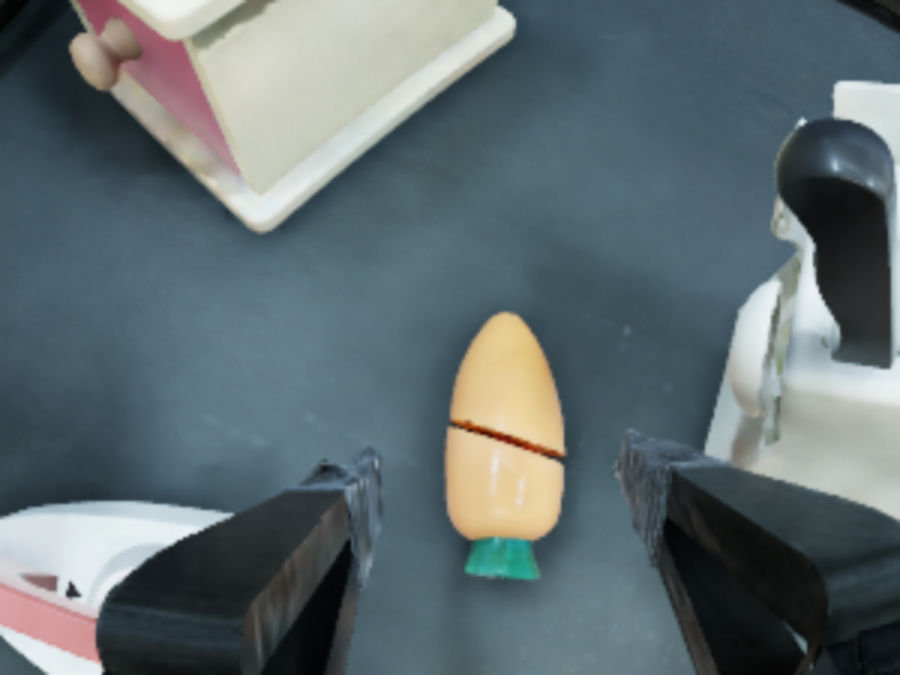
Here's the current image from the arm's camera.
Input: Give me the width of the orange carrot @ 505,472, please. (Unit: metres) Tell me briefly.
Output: The estimated width of the orange carrot @ 505,472 is 0.032 m.
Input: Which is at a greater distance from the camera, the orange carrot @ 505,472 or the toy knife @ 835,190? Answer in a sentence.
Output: In this photo, of the orange carrot @ 505,472 and the toy knife @ 835,190, the more distant one is the orange carrot.
